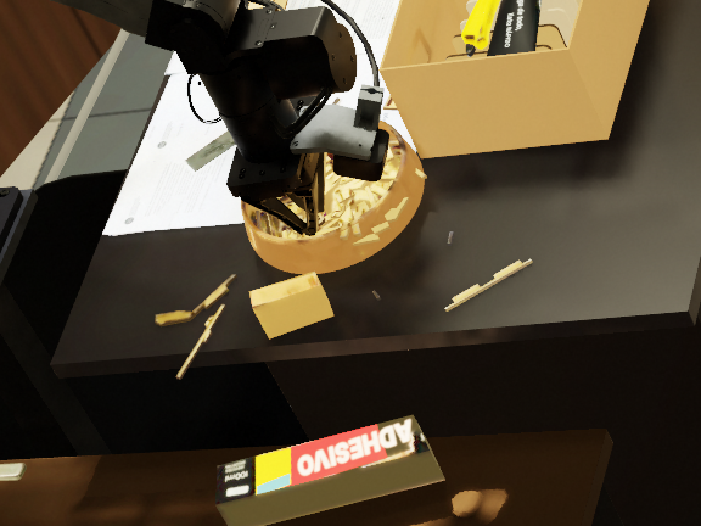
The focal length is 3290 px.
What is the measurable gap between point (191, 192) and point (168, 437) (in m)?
0.351

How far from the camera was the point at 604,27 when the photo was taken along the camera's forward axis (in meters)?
2.816

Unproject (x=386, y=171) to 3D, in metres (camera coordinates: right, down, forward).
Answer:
(0.031, -0.079, 2.837)

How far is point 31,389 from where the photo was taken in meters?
3.074

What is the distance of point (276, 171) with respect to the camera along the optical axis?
9.017 feet

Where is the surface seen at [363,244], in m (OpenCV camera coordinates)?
(0.011, -0.016, 2.789)

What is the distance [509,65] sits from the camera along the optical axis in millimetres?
2768

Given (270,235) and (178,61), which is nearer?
(270,235)

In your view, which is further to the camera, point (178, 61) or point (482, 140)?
point (178, 61)

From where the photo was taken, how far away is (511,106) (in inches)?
110.49

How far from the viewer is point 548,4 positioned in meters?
2.875

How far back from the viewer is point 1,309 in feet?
9.936

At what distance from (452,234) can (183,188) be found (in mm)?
305

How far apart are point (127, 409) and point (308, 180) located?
0.594 meters

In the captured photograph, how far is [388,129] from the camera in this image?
9.377 ft

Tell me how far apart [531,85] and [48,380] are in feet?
1.957
